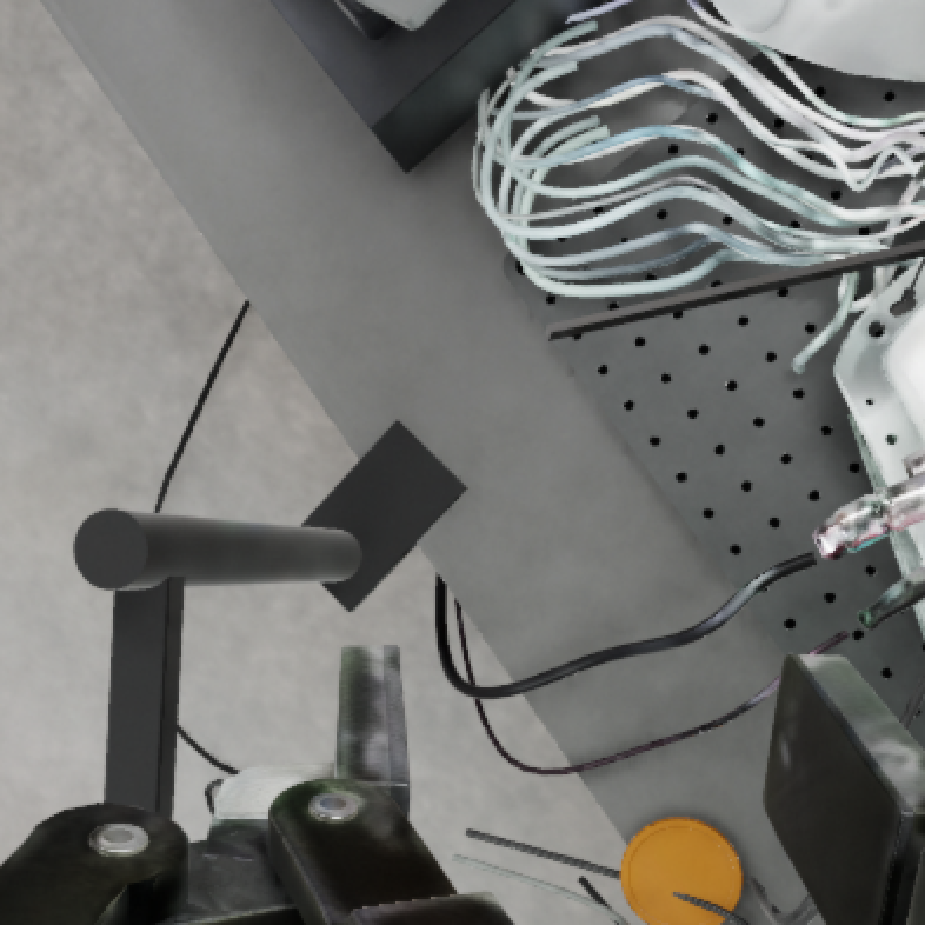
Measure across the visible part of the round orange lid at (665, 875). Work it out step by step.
Real size ~ 6.7 cm
Edges: (621, 875), (740, 875)
Size in the image = 740 - 621 = 119 px
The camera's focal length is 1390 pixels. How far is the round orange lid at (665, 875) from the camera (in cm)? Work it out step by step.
Depth = focal length * real size / size in the image = 1390 * 6.7 / 119 = 78.3 cm
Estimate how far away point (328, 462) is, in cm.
174.3
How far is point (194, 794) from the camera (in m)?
1.818
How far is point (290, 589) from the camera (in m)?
1.765
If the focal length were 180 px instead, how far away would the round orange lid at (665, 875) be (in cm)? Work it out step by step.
Depth = focal length * real size / size in the image = 180 * 6.7 / 119 = 10.1 cm
